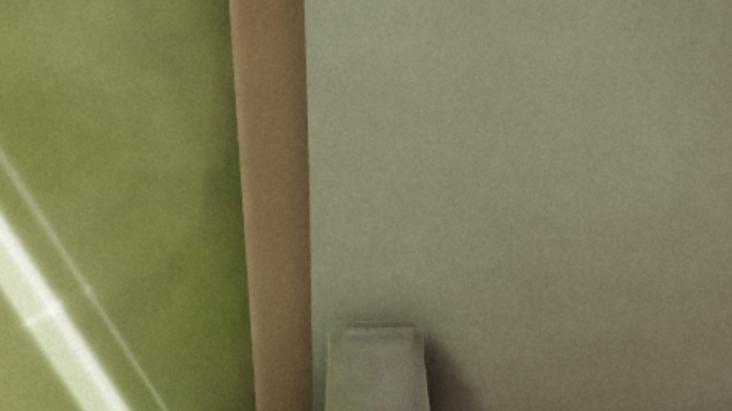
What's the camera's distance to point column 698, row 10? Use cm. Digits only.
Answer: 8.2
the depth at the pinkish-brown folder near column 264, row 107? Use cm. Digits only.
Answer: 8.5
how far away is the pinkish-brown folder near column 264, row 107 from point column 194, row 85
Use cm. Digits only.
Answer: 0.7
From the camera, how far is point column 485, row 94? Use cm. Digits only.
Answer: 8.4
Please tell me the depth of point column 194, row 85 as seen from the camera. Use cm. Digits only.
Answer: 8.7
